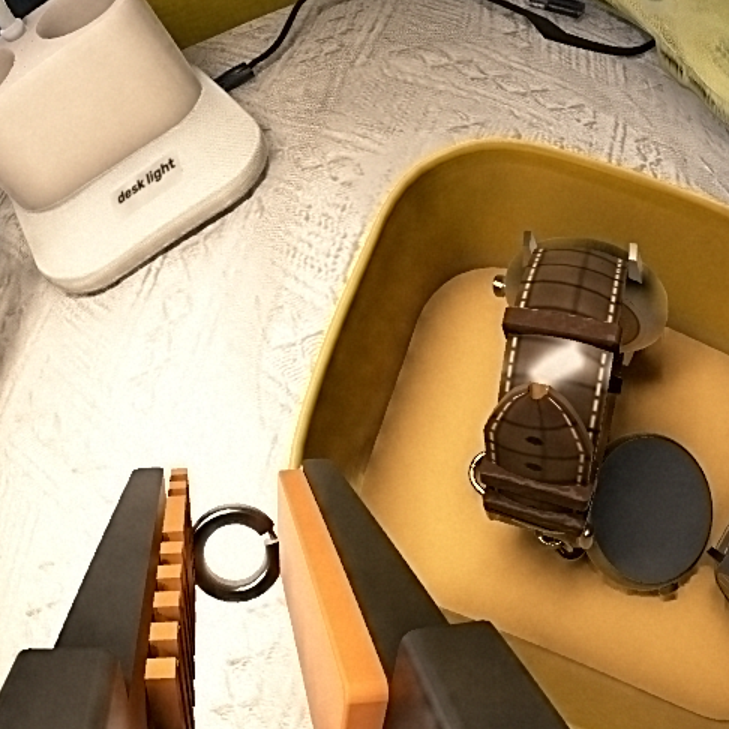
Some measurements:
### Say which is nearer to the lens: the dark metallic ring at (260,576) or the yellow-green tissue pack at (686,81).
1: the dark metallic ring
2: the yellow-green tissue pack
1

### What is the direct line distance between the dark metallic ring at (260,576) and the brown strap wristwatch at (546,440)?
1: 4.7 cm
2: 3.0 cm
3: 2.0 cm
4: 1.3 cm
1

### Camera distance of point (194,168)?
1: 38.7 cm
2: 18.9 cm
2

### Can you tell if point (542,464) is closer to the camera than the white desk lamp at (177,155)?
1: No
2: Yes
2

### Of the brown strap wristwatch at (546,440) and point (48,260), which one is farther from the camera?
1: point (48,260)
2: the brown strap wristwatch at (546,440)
1

### Which one is closer to the lens, point (425,428) or point (351,321), in this image?
1: point (425,428)
2: point (351,321)
2

